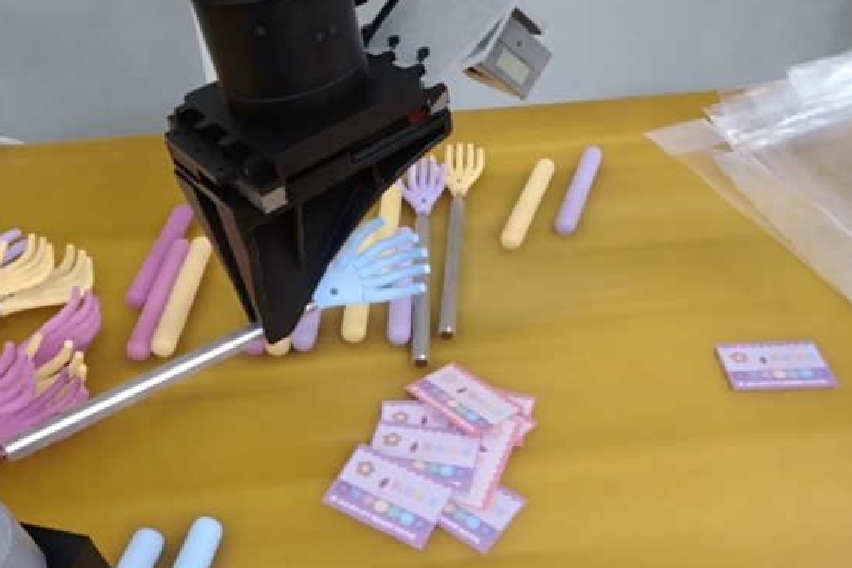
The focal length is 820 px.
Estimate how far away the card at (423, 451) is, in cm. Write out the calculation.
Physical span ≈ 5.2 cm
Edges: (373, 439), (475, 464)
Span in pixels = sqrt((475 - 373)^2 + (464 - 439)^2) = 105 px
Distance = focal length * physical span / span in pixels = 820 * 5.2 / 105 = 40.6 cm
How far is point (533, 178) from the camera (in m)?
0.572
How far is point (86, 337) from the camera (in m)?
0.449
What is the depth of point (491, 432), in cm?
39.5
